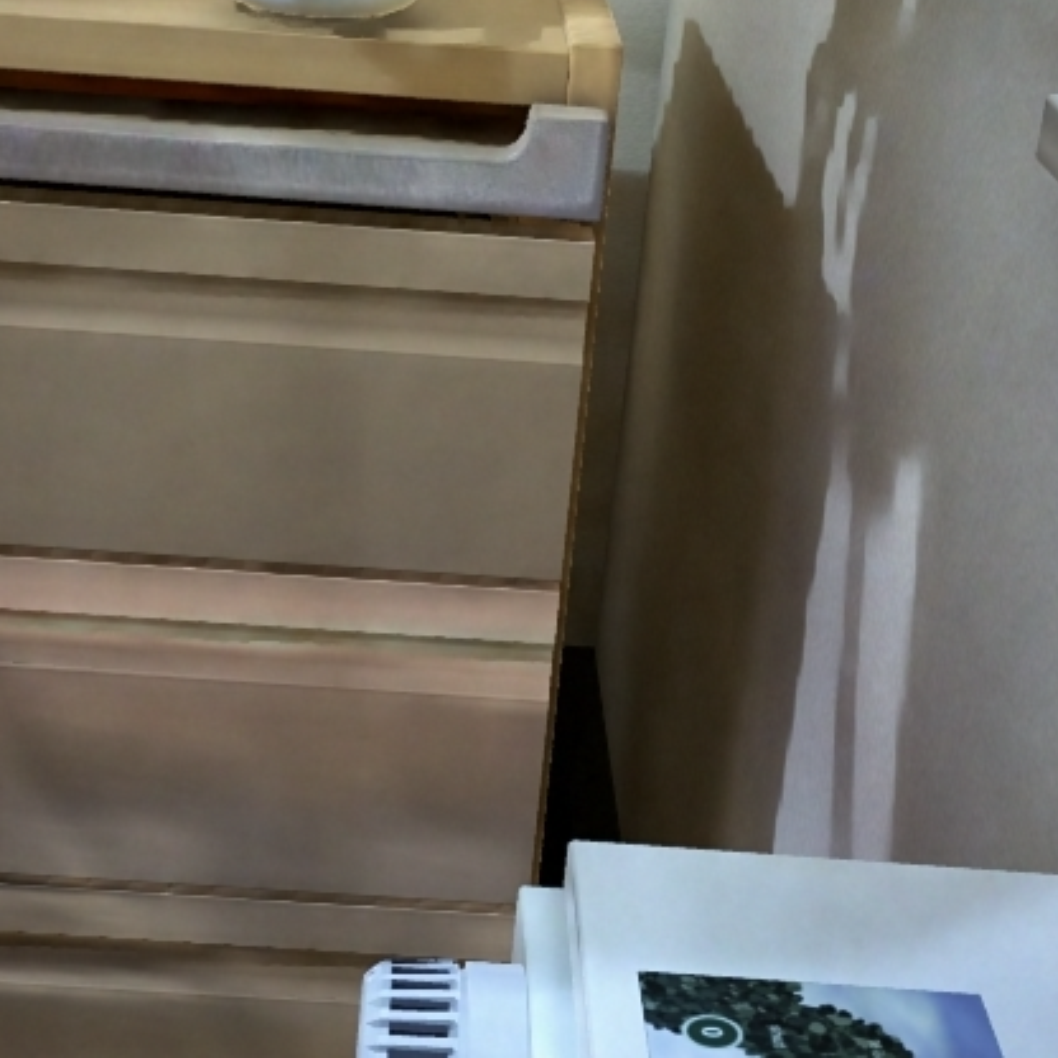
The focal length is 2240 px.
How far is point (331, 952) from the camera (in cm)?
89.0
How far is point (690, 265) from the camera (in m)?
1.310
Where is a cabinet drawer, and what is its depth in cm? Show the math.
Location: (41, 395)
Opposite edges: (21, 546), (44, 188)
Apparent size = √((44 - 21)² + (546 - 188)²) = 359 px
Real size ≈ 13.6 cm
Depth = focal length · real size / apparent size = 2240 · 13.6 / 359 = 84.9 cm
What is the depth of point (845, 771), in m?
0.805
